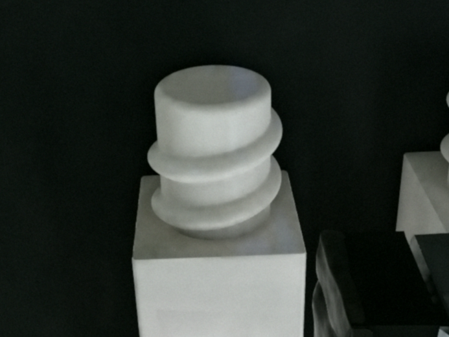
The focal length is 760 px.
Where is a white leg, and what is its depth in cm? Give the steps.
Pixel: (199, 231)
Edges: (134, 278), (305, 278)
Size in pixels = 305 − 134 = 171 px
Real size ≈ 3.0 cm
Depth = focal length × real size / size in pixels = 760 × 3.0 / 171 = 13.3 cm
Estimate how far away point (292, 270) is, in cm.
13.2
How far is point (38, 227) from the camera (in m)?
0.163
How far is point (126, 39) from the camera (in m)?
0.142
